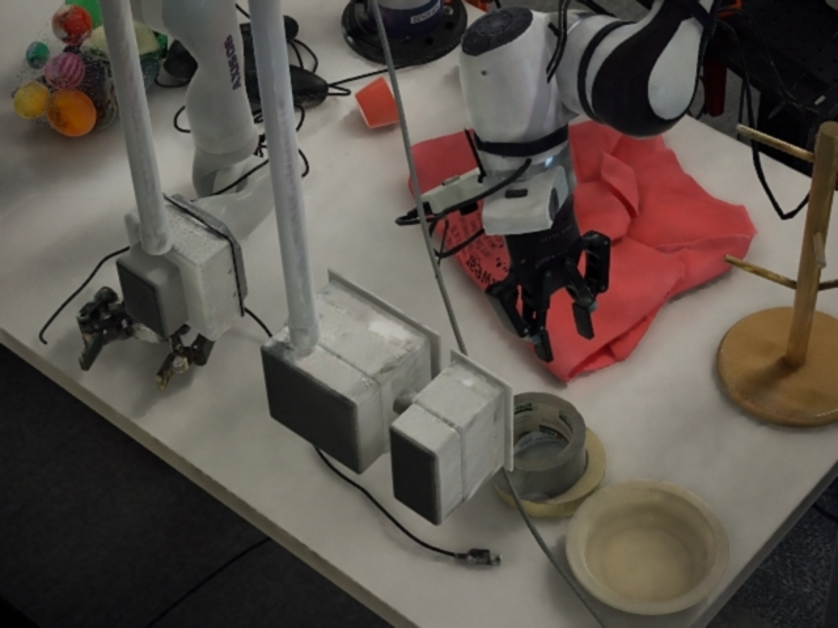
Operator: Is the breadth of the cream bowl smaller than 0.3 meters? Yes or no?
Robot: yes
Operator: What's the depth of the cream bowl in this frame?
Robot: 1.9 meters
